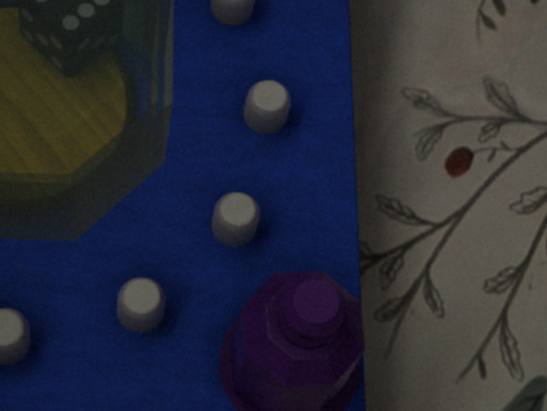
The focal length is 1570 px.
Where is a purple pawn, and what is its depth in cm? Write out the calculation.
Pixel: (275, 351)
Endpoints: (245, 303), (342, 386)
Size in the image = sqrt((342 - 245)**2 + (386 - 303)**2) = 128 px
Real size ~ 2.5 cm
Distance from the camera = focal length * real size / size in the image = 1570 * 2.5 / 128 = 30.7 cm
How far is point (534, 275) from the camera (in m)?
0.364
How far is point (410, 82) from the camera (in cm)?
37.7
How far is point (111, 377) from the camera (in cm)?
30.5
